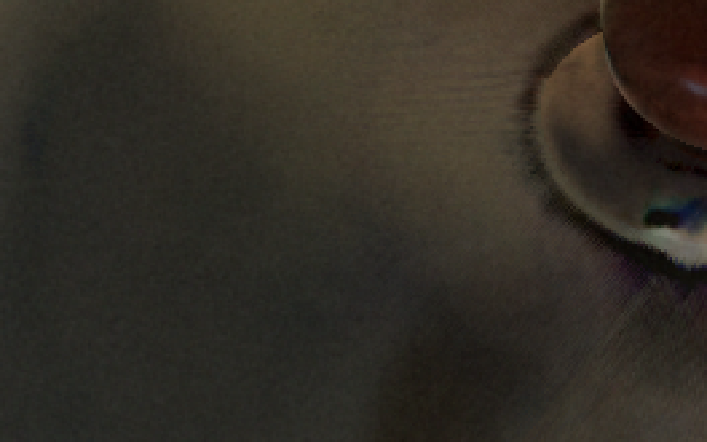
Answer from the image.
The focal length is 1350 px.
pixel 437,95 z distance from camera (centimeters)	22.5
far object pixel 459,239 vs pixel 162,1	pixel 162,1
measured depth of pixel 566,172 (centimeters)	21.2
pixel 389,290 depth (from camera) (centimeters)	20.5
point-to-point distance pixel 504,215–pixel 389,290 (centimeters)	2.2
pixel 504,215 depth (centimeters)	20.9
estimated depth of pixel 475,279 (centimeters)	20.4
